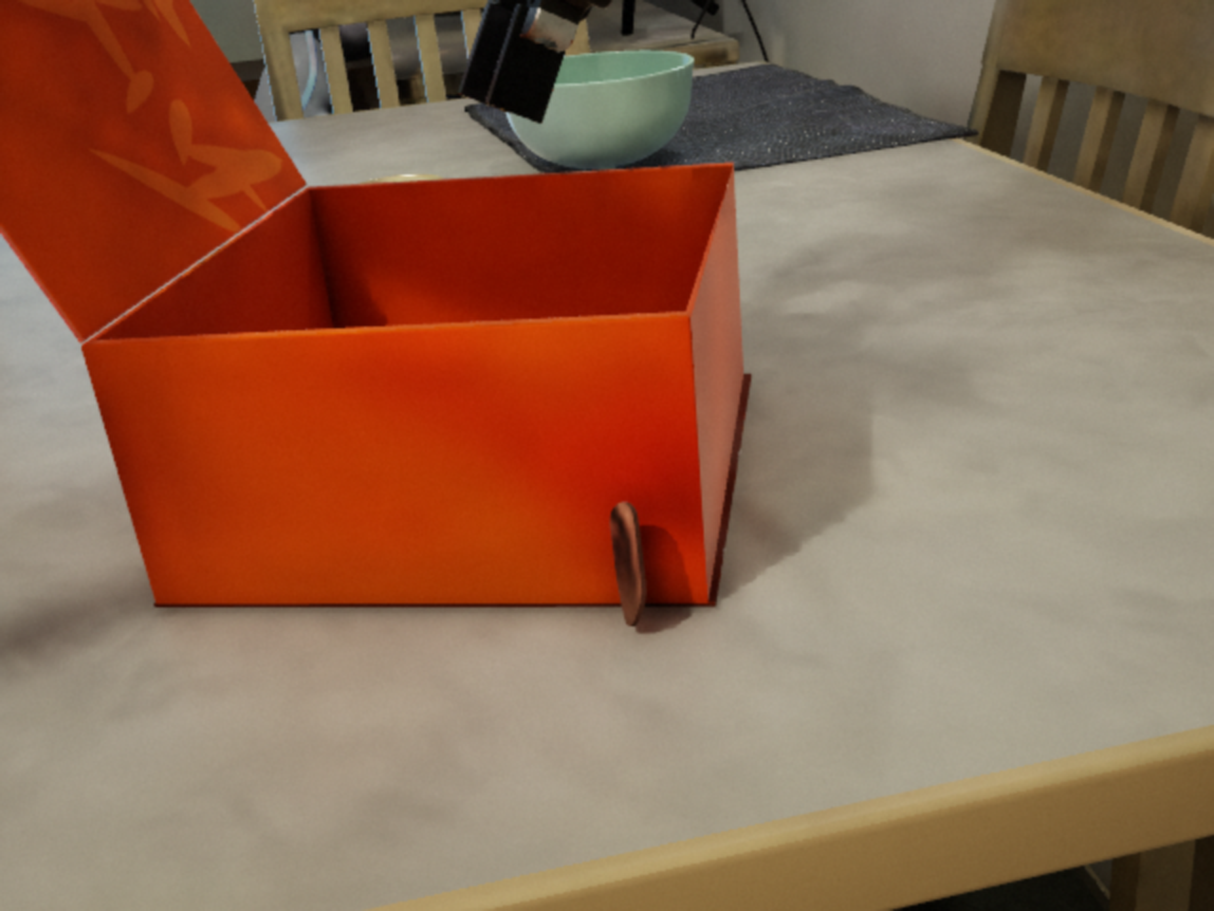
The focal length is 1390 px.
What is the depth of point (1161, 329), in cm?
65.3
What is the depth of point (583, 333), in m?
0.424
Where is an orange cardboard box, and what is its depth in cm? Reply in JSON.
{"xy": [241, 422], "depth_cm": 45.0}
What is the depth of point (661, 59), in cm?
110.0
